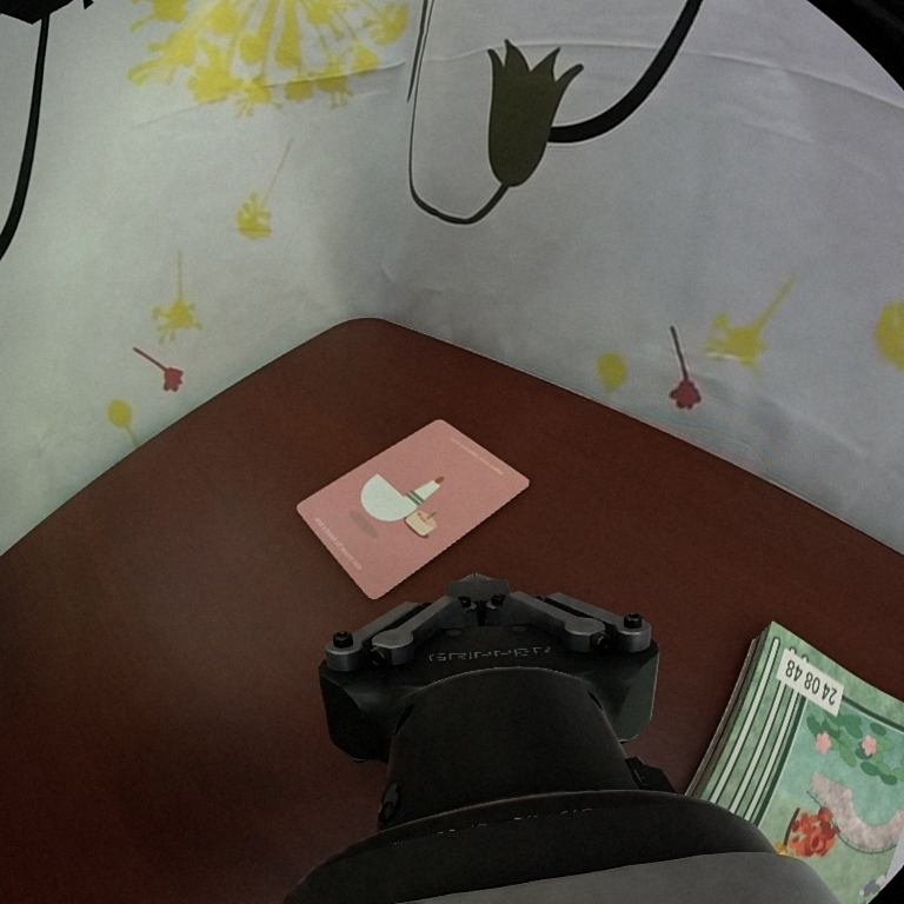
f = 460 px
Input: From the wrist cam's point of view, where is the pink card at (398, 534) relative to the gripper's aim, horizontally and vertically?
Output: 0.044 meters to the left, then 0.008 meters up
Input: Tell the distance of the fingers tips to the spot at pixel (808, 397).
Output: about 0.248 meters
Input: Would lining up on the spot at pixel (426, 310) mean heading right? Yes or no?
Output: no
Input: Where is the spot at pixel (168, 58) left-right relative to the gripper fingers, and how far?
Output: 0.239 meters to the left
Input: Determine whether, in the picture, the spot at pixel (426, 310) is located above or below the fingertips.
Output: above
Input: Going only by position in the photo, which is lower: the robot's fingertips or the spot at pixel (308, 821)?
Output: the spot at pixel (308, 821)
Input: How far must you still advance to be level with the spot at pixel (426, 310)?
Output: about 0.239 meters
